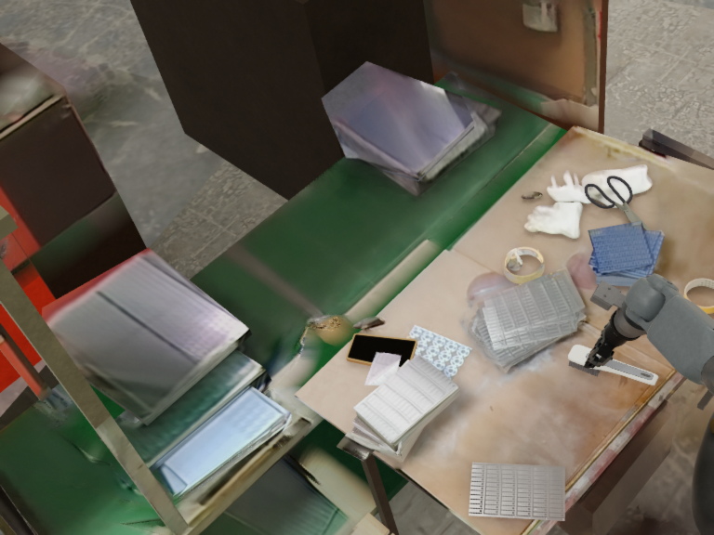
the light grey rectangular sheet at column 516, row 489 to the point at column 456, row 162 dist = 1.03 m
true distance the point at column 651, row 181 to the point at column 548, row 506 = 0.93 m
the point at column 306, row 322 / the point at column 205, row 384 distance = 0.31 m
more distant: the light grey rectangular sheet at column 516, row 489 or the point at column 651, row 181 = the point at column 651, row 181
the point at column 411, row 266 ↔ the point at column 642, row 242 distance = 0.58 m
